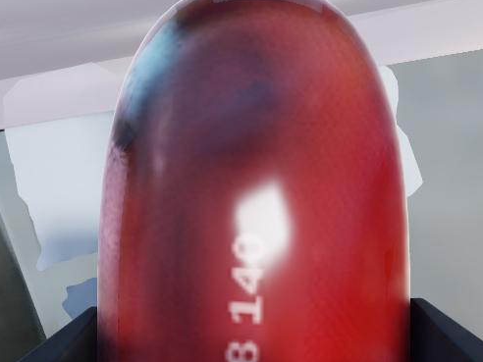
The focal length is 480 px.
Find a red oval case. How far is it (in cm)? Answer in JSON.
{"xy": [282, 227], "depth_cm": 9.0}
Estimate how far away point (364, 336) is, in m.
0.094
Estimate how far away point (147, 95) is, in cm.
9.3
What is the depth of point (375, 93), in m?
0.098
